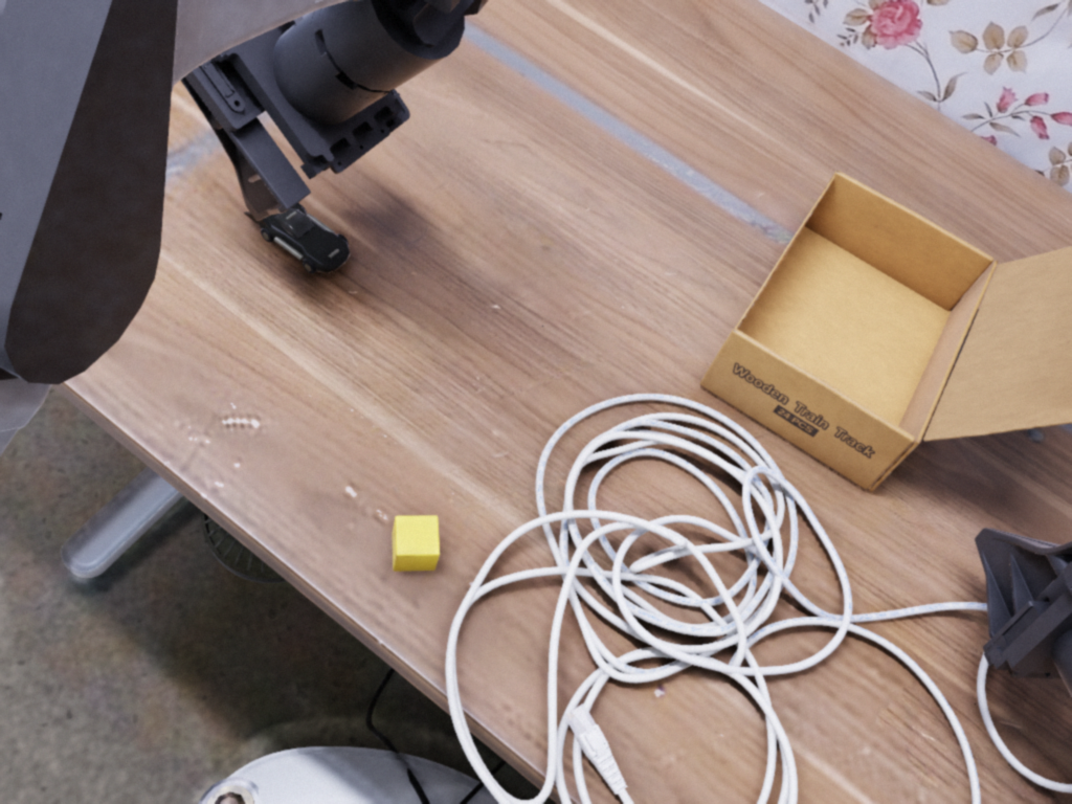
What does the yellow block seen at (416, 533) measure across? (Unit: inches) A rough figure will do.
1
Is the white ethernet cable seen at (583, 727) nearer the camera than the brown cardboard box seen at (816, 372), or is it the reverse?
white ethernet cable
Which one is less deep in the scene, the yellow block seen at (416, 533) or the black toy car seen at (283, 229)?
yellow block
